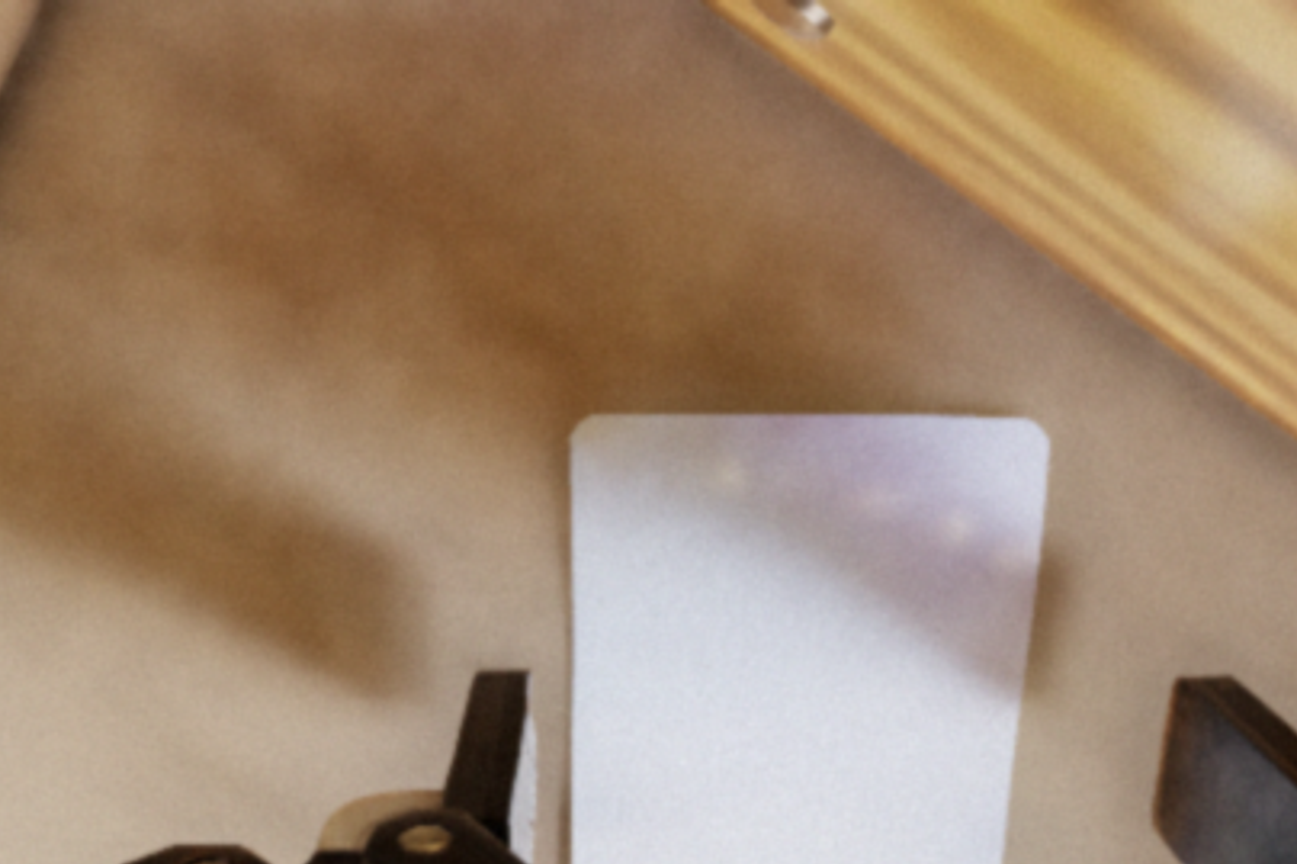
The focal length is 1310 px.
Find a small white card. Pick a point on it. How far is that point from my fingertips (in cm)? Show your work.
Where the fingertips would meet: at (837, 708), depth ≈ 17.3 cm
Small white card: at (833, 756), depth ≈ 17.9 cm
Forward = object depth - fingertip depth = 17.9 - 17.3 = 0.6 cm
Right of the fingertips ≈ 0.1 cm
Down from the fingertips ≈ 0.7 cm
Straight-line distance = √(forward² + right² + down²) = √(0.6² + 0.1² + 0.7²) = 0.9 cm
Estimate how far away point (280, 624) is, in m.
0.17
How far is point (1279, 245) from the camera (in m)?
0.08
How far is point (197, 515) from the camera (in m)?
0.17
